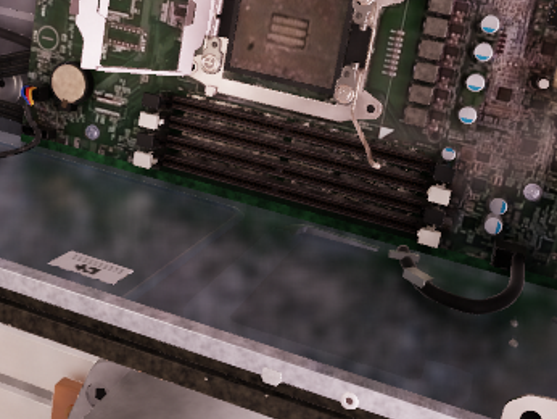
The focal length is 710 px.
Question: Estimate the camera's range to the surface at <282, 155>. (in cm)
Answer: Roughly 34.9 cm

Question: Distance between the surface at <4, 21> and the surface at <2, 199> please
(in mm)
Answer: Roughly 132 mm

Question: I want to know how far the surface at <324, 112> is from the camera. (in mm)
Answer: Roughly 342 mm

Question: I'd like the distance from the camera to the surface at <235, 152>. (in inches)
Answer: Roughly 14.0 in

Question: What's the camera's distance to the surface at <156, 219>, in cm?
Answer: Roughly 32.8 cm

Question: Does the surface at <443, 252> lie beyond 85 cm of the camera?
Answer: No

